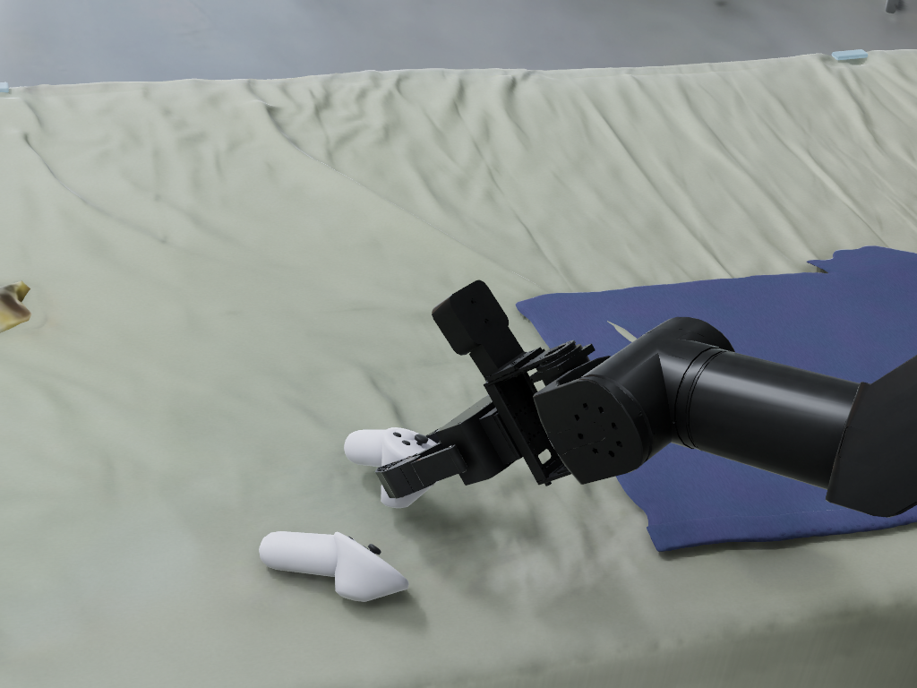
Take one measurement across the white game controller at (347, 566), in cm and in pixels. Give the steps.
True span ≈ 13.7 cm
Opposite edges: (264, 537), (408, 588)
Apparent span = √((408 − 264)² + (588 − 537)²) = 153 px
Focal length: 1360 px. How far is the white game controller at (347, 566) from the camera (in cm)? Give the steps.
Depth = focal length × true span ÷ apparent span = 1360 × 13.7 ÷ 153 = 121.8 cm
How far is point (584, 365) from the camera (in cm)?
105.0
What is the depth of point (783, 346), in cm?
157.0
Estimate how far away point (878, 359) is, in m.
1.57
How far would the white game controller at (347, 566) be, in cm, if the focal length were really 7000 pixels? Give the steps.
Depth = focal length × true span ÷ apparent span = 7000 × 13.7 ÷ 153 = 626.8 cm
